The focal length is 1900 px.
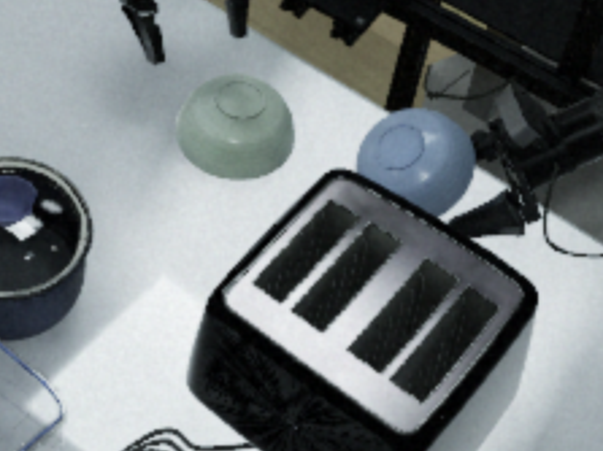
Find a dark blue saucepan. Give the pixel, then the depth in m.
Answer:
[39, 320], 1.847 m

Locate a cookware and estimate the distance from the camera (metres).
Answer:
[22, 241], 1.817 metres

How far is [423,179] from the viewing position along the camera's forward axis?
196.0cm

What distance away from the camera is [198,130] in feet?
6.590

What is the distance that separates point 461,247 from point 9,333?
1.463 ft

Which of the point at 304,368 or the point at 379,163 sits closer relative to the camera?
the point at 304,368

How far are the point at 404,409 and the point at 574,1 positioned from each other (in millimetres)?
827

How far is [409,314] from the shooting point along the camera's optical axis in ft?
6.086

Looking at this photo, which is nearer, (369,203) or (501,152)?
(369,203)

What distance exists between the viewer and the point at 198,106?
201.7 cm

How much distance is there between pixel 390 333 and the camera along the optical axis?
1826 mm

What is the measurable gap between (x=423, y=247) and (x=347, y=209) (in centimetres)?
8.1

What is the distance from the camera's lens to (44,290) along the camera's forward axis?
5.925ft

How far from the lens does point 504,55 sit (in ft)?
7.472

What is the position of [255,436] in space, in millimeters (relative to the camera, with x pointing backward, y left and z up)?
(-1800, 43, -199)

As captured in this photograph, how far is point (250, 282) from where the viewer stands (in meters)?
1.745

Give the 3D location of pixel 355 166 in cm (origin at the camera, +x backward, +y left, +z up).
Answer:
(-202.1, -5.8, 6.3)

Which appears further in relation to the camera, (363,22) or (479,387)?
(363,22)

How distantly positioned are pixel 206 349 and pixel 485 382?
0.848 ft

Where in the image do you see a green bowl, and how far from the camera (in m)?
(239,112), 2.009 m
